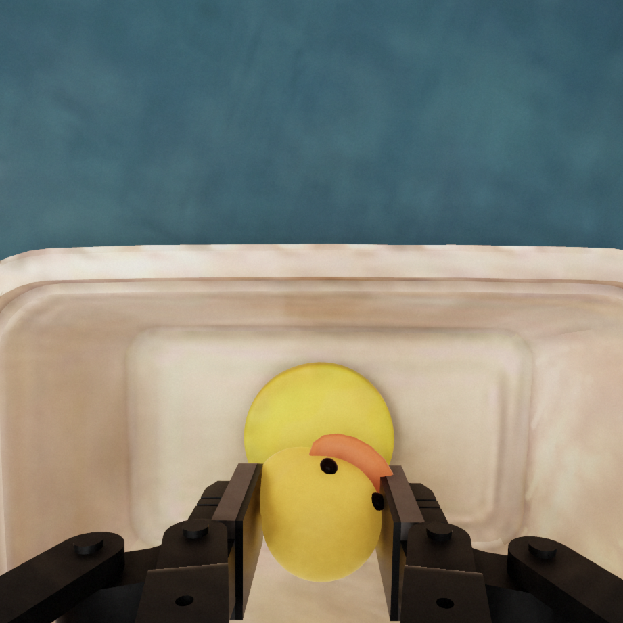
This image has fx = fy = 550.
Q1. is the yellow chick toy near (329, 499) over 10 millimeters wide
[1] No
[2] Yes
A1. 2

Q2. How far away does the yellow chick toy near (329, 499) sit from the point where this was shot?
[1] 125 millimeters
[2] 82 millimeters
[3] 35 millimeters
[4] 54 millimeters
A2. 1

